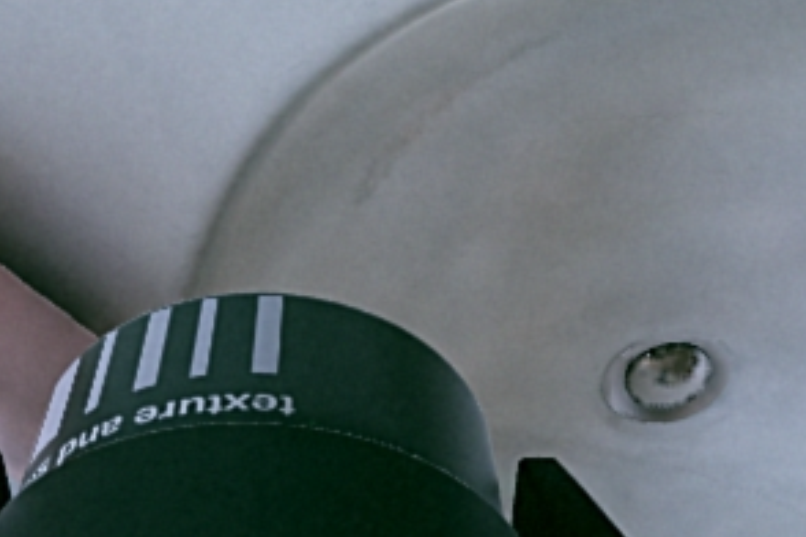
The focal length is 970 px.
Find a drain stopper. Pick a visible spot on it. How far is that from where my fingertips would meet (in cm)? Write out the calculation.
Where the fingertips would meet: at (264, 507), depth ≈ 13.8 cm
Drain stopper: at (686, 376), depth ≈ 40.4 cm
Ahead = object depth − fingertip depth = 40.4 − 13.8 = 26.6 cm
Right of the fingertips ≈ 15.5 cm
Down from the fingertips ≈ 1.0 cm
Straight-line distance = √(ahead² + right² + down²) = √(26.6² + 15.5² + 1.0²) = 30.8 cm
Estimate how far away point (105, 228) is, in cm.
19.9
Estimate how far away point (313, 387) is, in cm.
11.5
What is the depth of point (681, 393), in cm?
40.9
